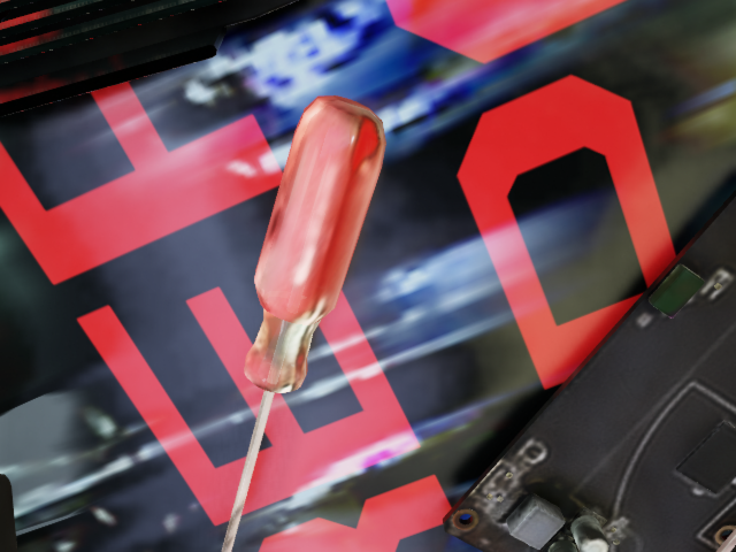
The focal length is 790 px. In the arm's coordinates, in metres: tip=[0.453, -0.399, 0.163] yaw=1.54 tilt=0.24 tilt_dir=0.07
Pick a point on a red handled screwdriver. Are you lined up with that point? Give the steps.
Red handled screwdriver: pixel (309, 229)
Where the gripper would land: (406, 237)
Error right in the image ≈ -0.017 m
Error up in the image ≈ 0.006 m
Image right, in the arm's axes = (cos(yaw), sin(yaw)) = (cos(1.54), sin(1.54)) = (0.031, 1.000)
Image up, in the arm's axes = (-sin(yaw), cos(yaw)) = (-1.000, 0.031)
Move = error right * image right + error up * image up = -0.017 * (0.031, 1.000) + 0.006 * (-1.000, 0.031) = (-0.007, -0.017) m
New position = tip + move = (0.453, -0.399) + (-0.007, -0.017) = (0.446, -0.416) m
Length of the move = sqrt((-0.007)^2 + (-0.017)^2) = 0.018 m
Lined up (within 0.02 m)? 0.018 < 0.02, so yes
